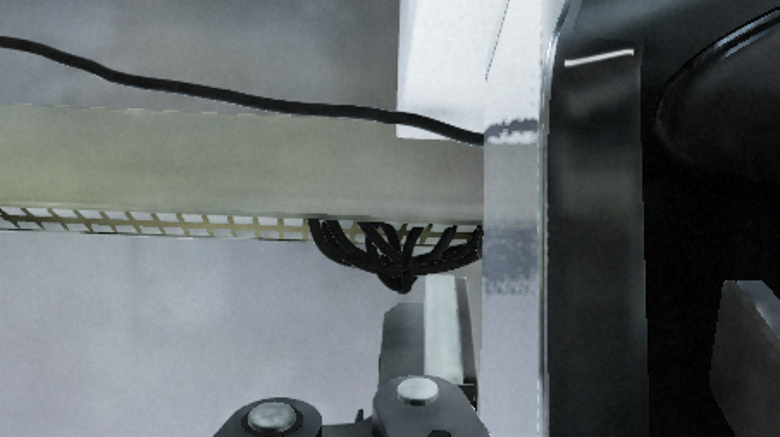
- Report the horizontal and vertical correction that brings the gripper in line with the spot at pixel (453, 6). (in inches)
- 0.9 inches left, 1.6 inches up
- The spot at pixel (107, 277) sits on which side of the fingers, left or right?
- Left
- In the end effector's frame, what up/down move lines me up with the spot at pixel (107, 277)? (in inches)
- 5.6 inches down
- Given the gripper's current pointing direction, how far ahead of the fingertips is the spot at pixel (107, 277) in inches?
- 12.6 inches
